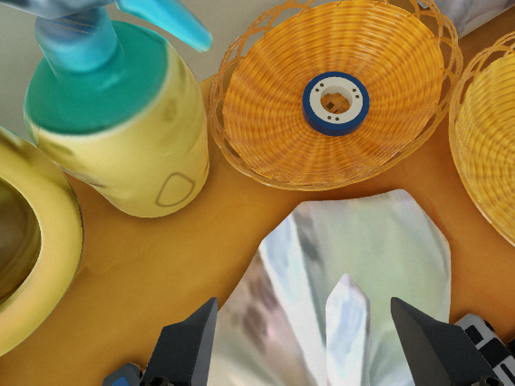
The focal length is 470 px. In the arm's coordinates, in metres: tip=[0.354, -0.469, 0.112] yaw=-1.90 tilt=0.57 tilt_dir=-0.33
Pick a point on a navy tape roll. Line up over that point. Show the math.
Navy tape roll: pixel (335, 82)
Spot straight below the gripper: (291, 317)
Error right in the image ≈ 0.038 m
Error up in the image ≈ 0.178 m
Image right, in the arm's axes = (cos(yaw), sin(yaw)) = (cos(-1.90), sin(-1.90)) = (-0.323, -0.946)
Image up, in the arm's axes = (-sin(yaw), cos(yaw)) = (0.946, -0.323)
Move = error right · image right + error up · image up = 0.038 · (-0.323, -0.946) + 0.178 · (0.946, -0.323) = (0.156, -0.093) m
Goal = tip + move = (0.354, -0.469) + (0.156, -0.093) = (0.510, -0.562) m
Distance to move = √(0.156² + (-0.093)²) = 0.182 m
Lined up before the move (within 0.02 m)? 0.182 ≥ 0.02, so no
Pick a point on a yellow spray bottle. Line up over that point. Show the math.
Yellow spray bottle: pixel (126, 147)
Spot straight below the gripper: (291, 317)
Error right in the image ≈ -0.086 m
Error up in the image ≈ 0.078 m
Image right, in the arm's axes = (cos(yaw), sin(yaw)) = (cos(-1.90), sin(-1.90)) = (-0.323, -0.946)
Image up, in the arm's axes = (-sin(yaw), cos(yaw)) = (0.946, -0.323)
Move = error right · image right + error up · image up = -0.086 · (-0.323, -0.946) + 0.078 · (0.946, -0.323) = (0.102, 0.056) m
Goal = tip + move = (0.354, -0.469) + (0.102, 0.056) = (0.456, -0.413) m
Distance to move = √(0.102² + 0.056²) = 0.116 m
Lined up before the move (within 0.02 m)? 0.116 ≥ 0.02, so no
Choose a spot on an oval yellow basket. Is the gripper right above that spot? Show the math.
Oval yellow basket: pixel (379, 43)
Spot straight below the gripper: (291, 317)
Error right in the image ≈ 0.077 m
Error up in the image ≈ 0.218 m
Image right, in the arm's axes = (cos(yaw), sin(yaw)) = (cos(-1.90), sin(-1.90)) = (-0.323, -0.946)
Image up, in the arm's axes = (-sin(yaw), cos(yaw)) = (0.946, -0.323)
Move = error right · image right + error up · image up = 0.077 · (-0.323, -0.946) + 0.218 · (0.946, -0.323) = (0.181, -0.143) m
Goal = tip + move = (0.354, -0.469) + (0.181, -0.143) = (0.535, -0.612) m
Distance to move = √(0.181² + (-0.143)²) = 0.231 m
Lined up (within 0.02 m)? 0.231 ≥ 0.02, so no
